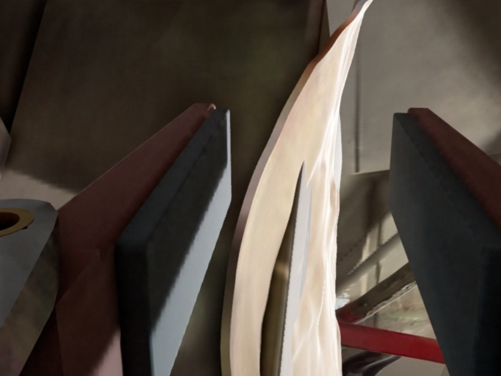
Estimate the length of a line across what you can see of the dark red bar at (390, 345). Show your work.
True span ≈ 3.6 cm
Edges: (389, 354), (393, 331)
Apparent span = √((393 - 389)² + (354 - 331)²) = 23 px
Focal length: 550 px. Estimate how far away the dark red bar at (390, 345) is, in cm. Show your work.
Distance from the camera = focal length · true span / apparent span = 550 · 3.6 / 23 = 86.1 cm
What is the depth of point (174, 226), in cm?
6.4
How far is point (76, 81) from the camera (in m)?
0.161
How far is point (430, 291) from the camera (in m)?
0.075
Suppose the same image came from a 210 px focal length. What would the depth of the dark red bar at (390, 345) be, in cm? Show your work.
Distance from the camera = focal length · true span / apparent span = 210 · 3.6 / 23 = 32.9 cm
